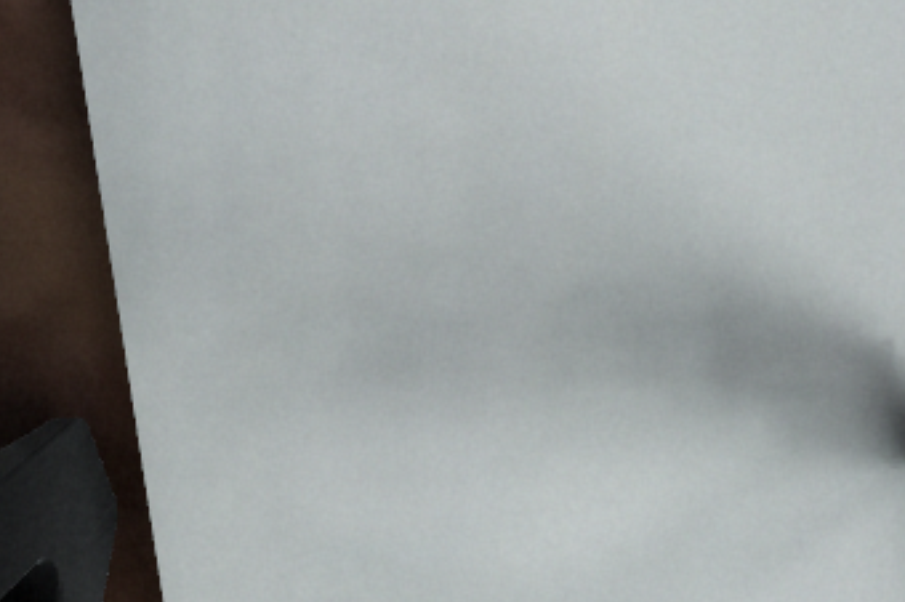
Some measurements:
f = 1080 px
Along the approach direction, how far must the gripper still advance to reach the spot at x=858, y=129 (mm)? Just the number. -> 12
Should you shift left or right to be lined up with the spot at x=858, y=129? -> right
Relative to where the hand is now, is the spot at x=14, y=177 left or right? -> left
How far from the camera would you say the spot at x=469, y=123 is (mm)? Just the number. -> 106
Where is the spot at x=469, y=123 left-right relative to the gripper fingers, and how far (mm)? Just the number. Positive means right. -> -4
